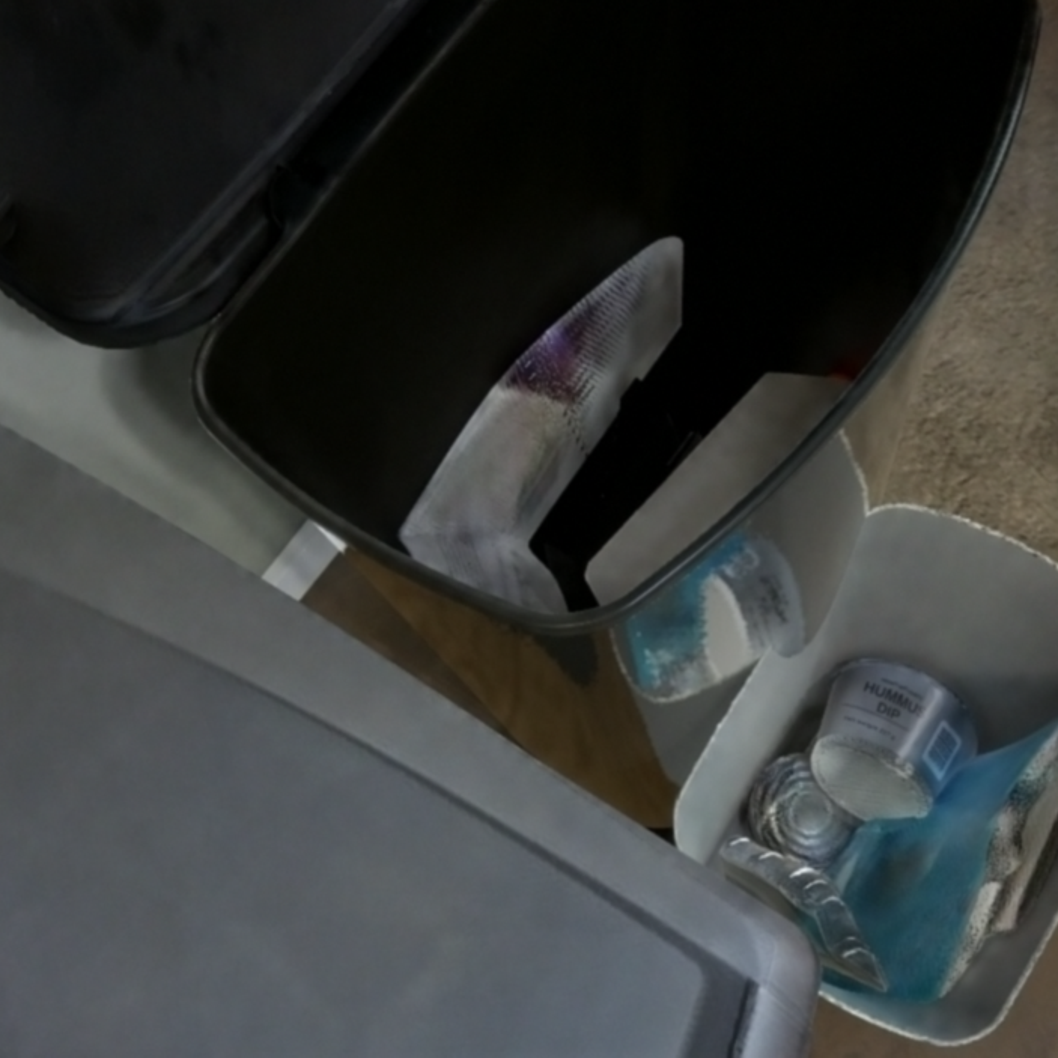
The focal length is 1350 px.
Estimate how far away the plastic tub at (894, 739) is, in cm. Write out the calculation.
True size ≈ 11.8 cm
Opposite edges: (832, 798), (937, 678)
Size in the image = √((937 − 832)² + (798 − 678)²) = 159 px
Depth = focal length × true size ÷ size in the image = 1350 × 11.8 ÷ 159 = 100.2 cm
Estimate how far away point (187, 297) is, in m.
0.63
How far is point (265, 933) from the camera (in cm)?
43.0
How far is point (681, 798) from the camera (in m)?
0.74
